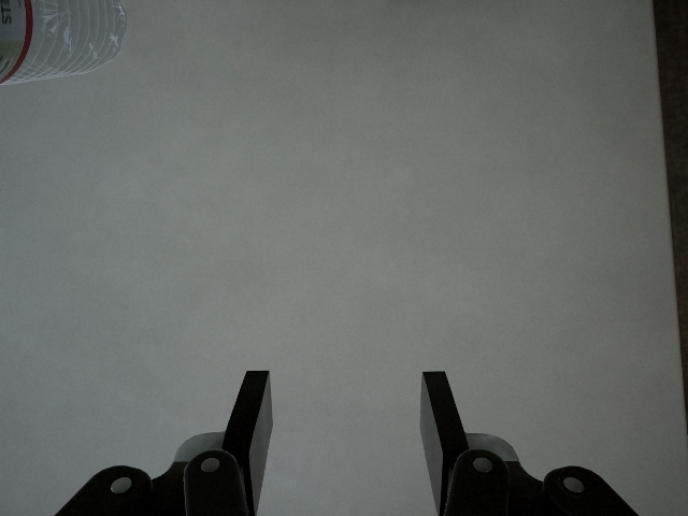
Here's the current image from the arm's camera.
From the look of it, point (x=103, y=182) is three hundred sixteen millimetres from the camera.
Measured in 3D, the distance from point (x=454, y=43) to point (x=470, y=158) is sixty-five millimetres.
Looking through the camera, point (x=470, y=158) is about three hundred eight millimetres away.
The z-distance from the camera to point (x=114, y=425) is three hundred eighty-six millimetres.
Point (x=127, y=153) has a depth from the camera of three hundred nine millimetres.
In the real scene, point (x=127, y=153) and point (x=195, y=364) are separated by one hundred fifty-one millimetres, point to point.
Going straight from point (x=175, y=294) to point (x=103, y=182) covers eighty-three millimetres.
